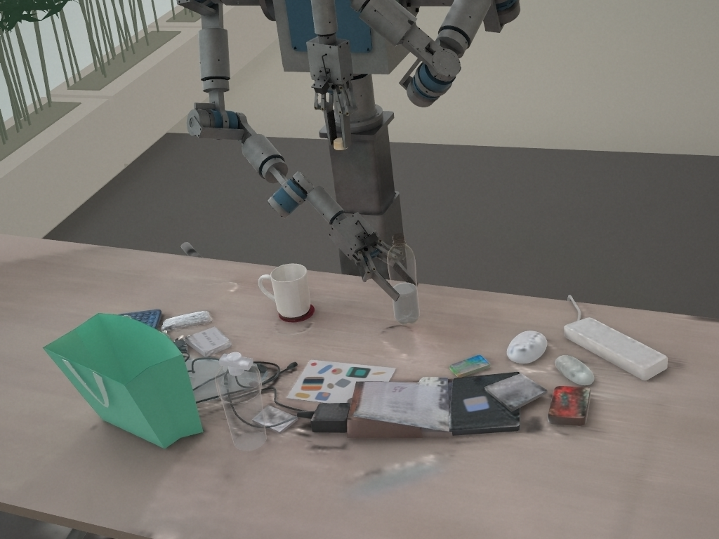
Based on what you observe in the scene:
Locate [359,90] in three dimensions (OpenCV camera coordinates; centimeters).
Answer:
(0.1, -43.1, 274.1)

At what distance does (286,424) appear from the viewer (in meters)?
2.366

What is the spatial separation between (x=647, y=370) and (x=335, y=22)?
3.121ft

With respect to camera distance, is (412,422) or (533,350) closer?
(412,422)

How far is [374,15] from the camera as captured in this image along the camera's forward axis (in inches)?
88.40

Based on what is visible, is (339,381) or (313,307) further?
(313,307)

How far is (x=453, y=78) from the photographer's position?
2.306 metres

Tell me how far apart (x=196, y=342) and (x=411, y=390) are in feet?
1.860

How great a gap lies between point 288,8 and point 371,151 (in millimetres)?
401

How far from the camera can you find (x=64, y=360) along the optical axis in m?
2.255

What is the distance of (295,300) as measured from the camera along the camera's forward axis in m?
2.694

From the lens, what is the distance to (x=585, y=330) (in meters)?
2.502

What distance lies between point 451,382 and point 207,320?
0.661 metres

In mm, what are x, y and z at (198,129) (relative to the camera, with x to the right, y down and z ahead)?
(-391, -340, 2771)

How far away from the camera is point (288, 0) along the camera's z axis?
2627 millimetres

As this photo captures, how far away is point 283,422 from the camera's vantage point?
2.366 meters

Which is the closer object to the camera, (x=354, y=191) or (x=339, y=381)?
(x=339, y=381)
